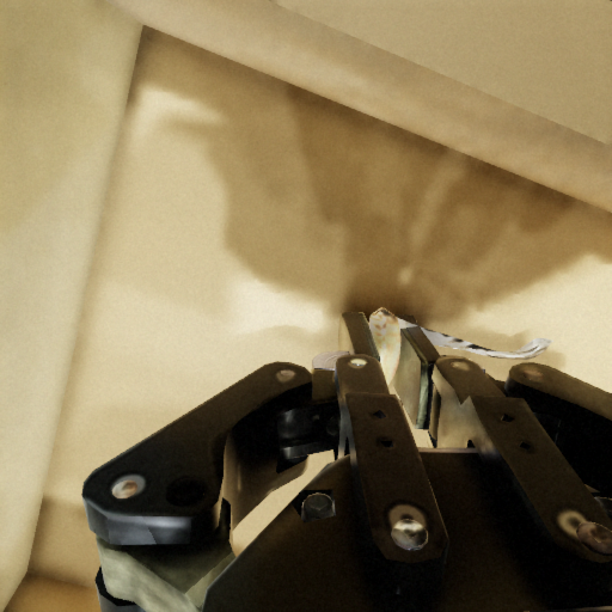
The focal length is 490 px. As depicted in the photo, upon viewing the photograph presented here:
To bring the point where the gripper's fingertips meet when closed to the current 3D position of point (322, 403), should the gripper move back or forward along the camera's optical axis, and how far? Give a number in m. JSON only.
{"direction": "back", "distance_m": 0.053}

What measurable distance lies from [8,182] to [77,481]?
140 mm

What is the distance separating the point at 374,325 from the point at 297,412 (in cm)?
4.5

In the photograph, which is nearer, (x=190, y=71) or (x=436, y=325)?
(x=190, y=71)

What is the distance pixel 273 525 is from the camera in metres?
0.079

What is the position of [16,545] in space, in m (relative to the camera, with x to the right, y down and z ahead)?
(-0.109, 0.090, 0.183)

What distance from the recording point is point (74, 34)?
10.3 centimetres

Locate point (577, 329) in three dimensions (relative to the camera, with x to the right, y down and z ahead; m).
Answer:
(0.098, 0.008, 0.175)

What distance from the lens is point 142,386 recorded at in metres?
0.181

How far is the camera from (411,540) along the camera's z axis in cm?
6.7

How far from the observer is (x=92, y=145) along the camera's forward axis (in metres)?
0.132

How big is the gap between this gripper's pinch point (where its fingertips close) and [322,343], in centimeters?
1.9

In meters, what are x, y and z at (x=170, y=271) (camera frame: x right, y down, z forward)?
(-0.046, -0.012, 0.165)

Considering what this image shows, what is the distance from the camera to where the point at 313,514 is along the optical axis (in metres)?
0.082

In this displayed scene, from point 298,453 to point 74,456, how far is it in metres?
0.115

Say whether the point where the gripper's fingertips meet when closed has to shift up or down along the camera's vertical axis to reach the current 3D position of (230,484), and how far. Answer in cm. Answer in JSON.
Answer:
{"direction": "down", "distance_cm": 2.5}

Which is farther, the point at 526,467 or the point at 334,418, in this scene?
the point at 334,418

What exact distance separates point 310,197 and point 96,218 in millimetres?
68

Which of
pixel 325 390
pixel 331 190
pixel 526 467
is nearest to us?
pixel 526 467

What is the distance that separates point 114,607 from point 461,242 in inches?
5.42

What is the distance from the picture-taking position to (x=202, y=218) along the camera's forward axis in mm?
159

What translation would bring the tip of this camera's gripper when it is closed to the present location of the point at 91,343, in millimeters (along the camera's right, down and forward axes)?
(-101, 2, 2)

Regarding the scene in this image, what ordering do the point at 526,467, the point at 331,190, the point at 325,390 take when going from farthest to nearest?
the point at 331,190, the point at 325,390, the point at 526,467

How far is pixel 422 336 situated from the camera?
0.151 metres

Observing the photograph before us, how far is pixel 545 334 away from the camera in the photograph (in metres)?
0.176

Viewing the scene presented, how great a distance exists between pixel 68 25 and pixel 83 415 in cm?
13.5

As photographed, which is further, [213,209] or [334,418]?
[213,209]
